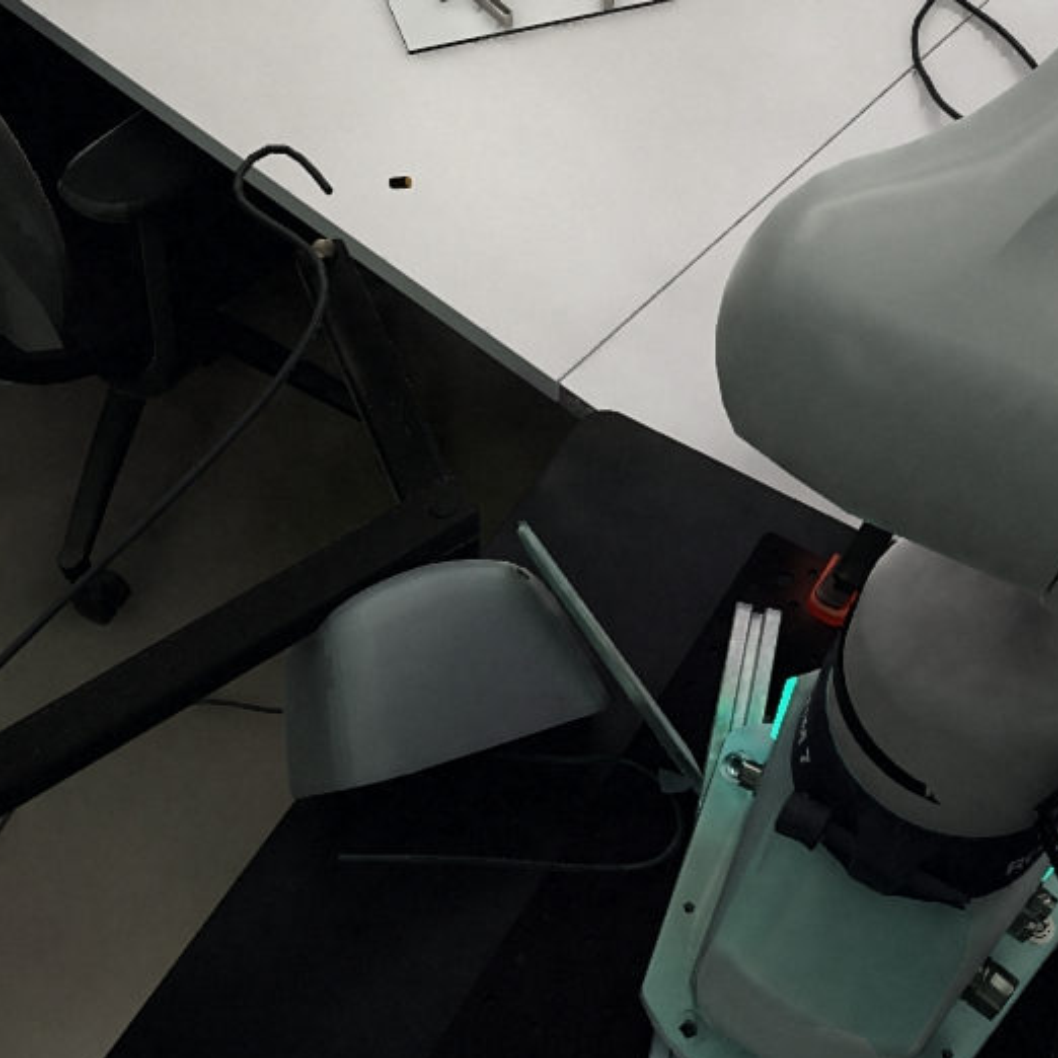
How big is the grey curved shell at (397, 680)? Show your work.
Actual size ≈ 15.2 cm
Opposite edges: (283, 720), (571, 621)
Apparent size = √((571 − 283)² + (720 − 621)²) = 305 px
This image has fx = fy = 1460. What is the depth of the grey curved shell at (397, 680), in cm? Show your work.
Depth = focal length × actual size ÷ apparent size = 1460 × 15.2 ÷ 305 = 72.8 cm
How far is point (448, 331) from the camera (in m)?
2.097
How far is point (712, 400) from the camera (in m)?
1.133
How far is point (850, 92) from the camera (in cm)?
131.5
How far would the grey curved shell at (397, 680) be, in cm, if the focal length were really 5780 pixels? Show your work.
Depth = focal length × actual size ÷ apparent size = 5780 × 15.2 ÷ 305 = 288.1 cm
